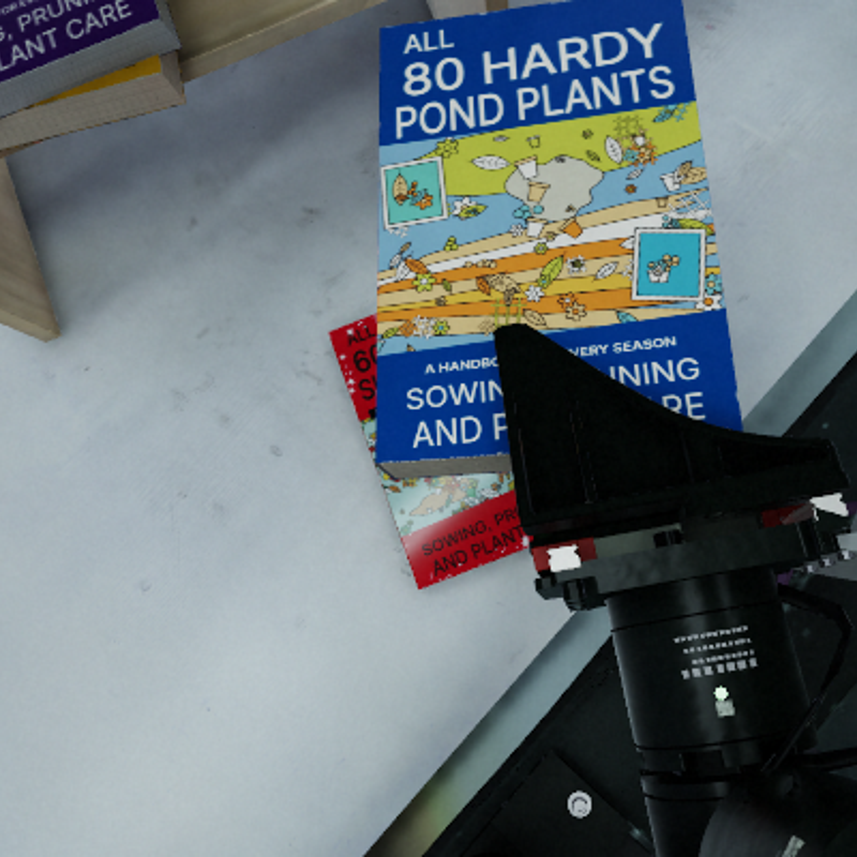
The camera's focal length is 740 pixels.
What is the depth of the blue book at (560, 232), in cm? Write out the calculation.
Real size ≈ 12.9 cm
Edge pixels: (377, 258), (710, 211)
Size in the image = √((710 − 377)² + (258 − 211)²) = 336 px
Depth = focal length × real size / size in the image = 740 × 12.9 / 336 = 28.4 cm
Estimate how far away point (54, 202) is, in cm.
60.2
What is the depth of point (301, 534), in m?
0.544
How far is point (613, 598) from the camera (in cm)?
24.6
